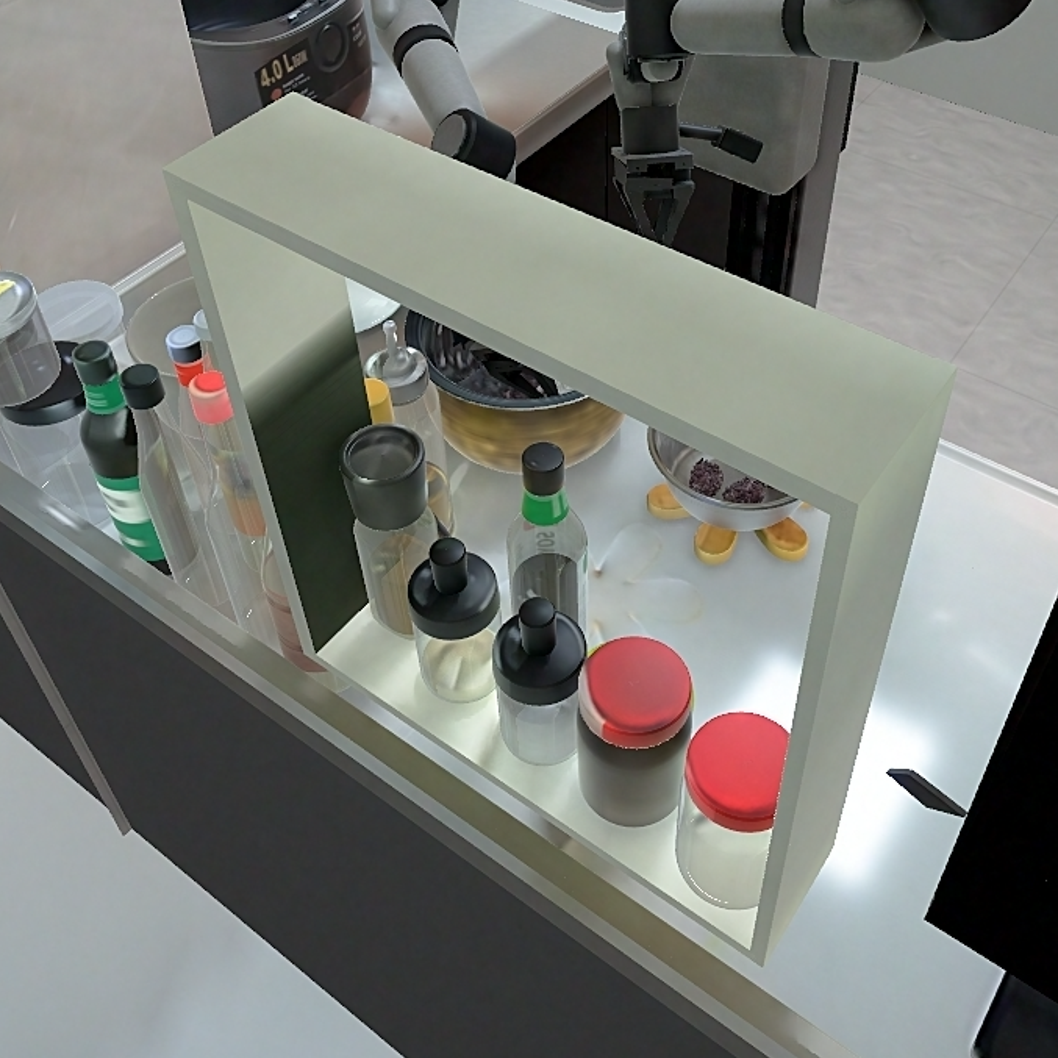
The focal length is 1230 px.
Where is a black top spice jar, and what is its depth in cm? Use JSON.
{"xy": [527, 680], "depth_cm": 78.4}
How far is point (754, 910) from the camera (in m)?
0.780
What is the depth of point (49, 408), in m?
1.088
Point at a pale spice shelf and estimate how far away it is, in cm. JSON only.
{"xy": [877, 414], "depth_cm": 50.7}
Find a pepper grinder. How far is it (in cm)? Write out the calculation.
Pixel: (393, 503)
Endpoints: (356, 540), (437, 522)
Size in pixels = √((437 − 356)² + (540 − 522)²) = 83 px
True size ≈ 5.7 cm
Distance from the camera = focal length × true size / size in pixels = 1230 × 5.7 / 83 = 84.5 cm
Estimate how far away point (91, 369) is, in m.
0.986
